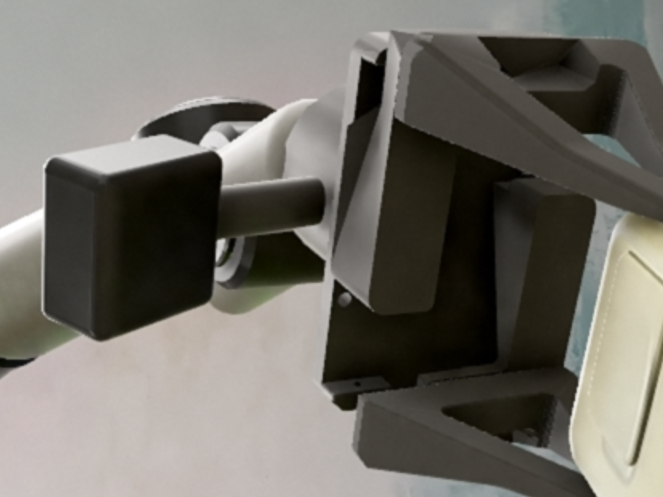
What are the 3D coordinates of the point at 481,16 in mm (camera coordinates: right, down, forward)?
(188, -288, 1484)

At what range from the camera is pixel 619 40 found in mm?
295

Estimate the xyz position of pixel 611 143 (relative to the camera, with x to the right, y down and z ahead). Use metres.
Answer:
(0.365, -0.137, 1.539)

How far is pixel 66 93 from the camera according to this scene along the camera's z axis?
1523mm

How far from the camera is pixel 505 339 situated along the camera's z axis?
1.067 feet

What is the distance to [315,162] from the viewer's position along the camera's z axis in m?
0.333

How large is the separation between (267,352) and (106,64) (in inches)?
17.73

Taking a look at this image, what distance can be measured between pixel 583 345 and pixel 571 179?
143.6cm

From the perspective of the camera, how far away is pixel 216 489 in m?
1.733

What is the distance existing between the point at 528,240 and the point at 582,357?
4.520 ft

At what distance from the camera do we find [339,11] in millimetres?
1484

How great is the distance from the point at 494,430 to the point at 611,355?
2.82 inches

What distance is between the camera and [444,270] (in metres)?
0.331

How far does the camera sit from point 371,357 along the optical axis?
0.330 m

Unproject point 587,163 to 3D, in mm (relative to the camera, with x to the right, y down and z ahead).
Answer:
(53, -17, 245)

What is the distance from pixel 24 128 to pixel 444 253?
1.296m

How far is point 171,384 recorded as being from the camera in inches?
65.77
